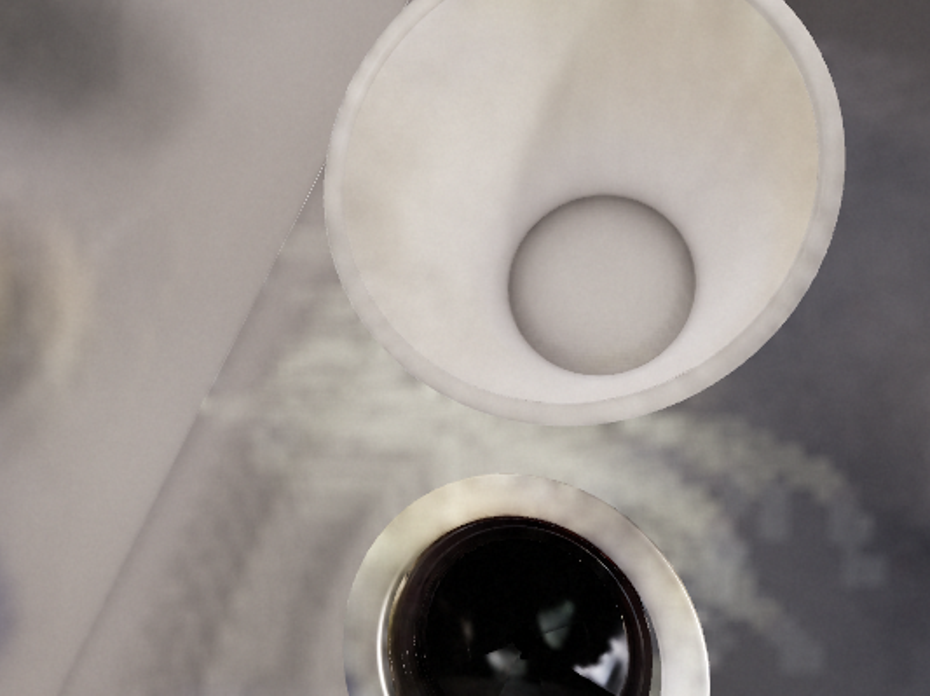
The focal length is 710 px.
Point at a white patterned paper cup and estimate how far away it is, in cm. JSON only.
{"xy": [571, 185], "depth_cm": 21.8}
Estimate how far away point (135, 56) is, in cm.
16.1
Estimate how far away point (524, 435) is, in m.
0.233
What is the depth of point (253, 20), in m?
0.189
